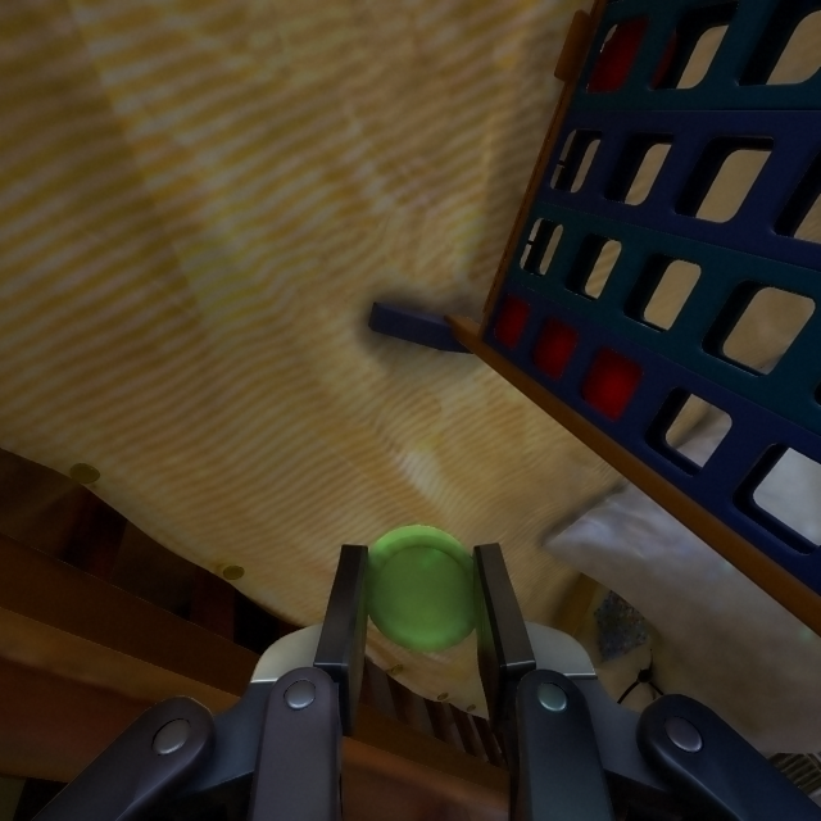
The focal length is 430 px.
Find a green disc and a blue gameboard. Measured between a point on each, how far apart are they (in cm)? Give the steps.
Green disc: at (408, 598), depth ≈ 11.6 cm
Blue gameboard: at (762, 119), depth ≈ 12.0 cm
Difference across the image ≈ 16.3 cm
Depth difference = 12.0 - 11.6 = 0.4 cm
Straight-line distance = sqrt(difference across the image^2 + depth difference^2) = sqrt(16.3^2 + 0.4^2) = 16.3 cm
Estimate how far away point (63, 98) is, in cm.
14.7
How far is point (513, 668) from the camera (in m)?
0.08
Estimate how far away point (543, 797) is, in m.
0.06
